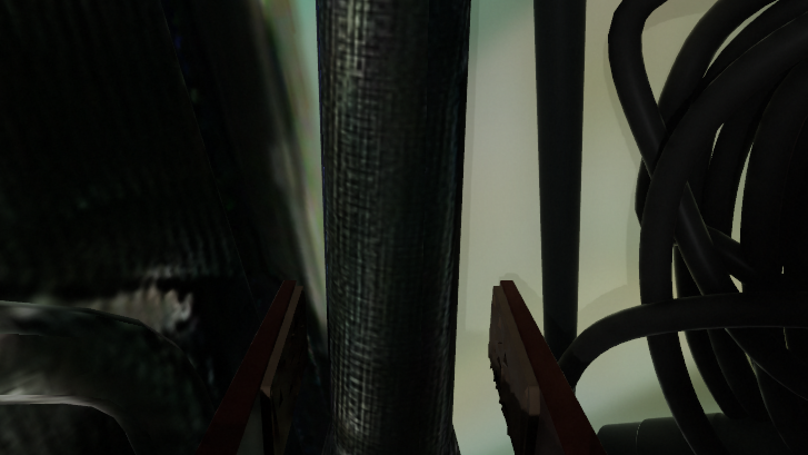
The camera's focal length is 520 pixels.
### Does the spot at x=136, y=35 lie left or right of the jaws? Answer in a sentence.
I'd say left.

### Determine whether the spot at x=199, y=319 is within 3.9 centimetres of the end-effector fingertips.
No

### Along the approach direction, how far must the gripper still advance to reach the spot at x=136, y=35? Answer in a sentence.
That'd be 1.7 centimetres.

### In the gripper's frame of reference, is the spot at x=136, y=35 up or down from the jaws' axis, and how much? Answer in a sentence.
It's 7.4 centimetres up.

